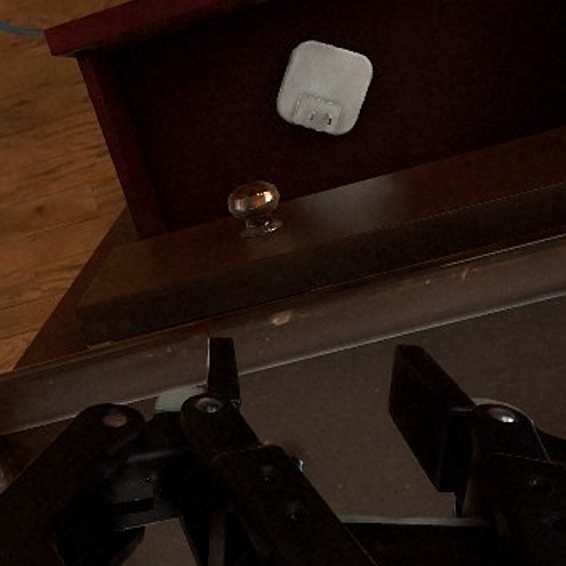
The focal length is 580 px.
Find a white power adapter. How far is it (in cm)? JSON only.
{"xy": [307, 85], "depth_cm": 41.9}
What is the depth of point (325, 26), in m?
0.42
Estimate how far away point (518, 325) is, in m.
0.23
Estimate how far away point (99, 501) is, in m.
0.12
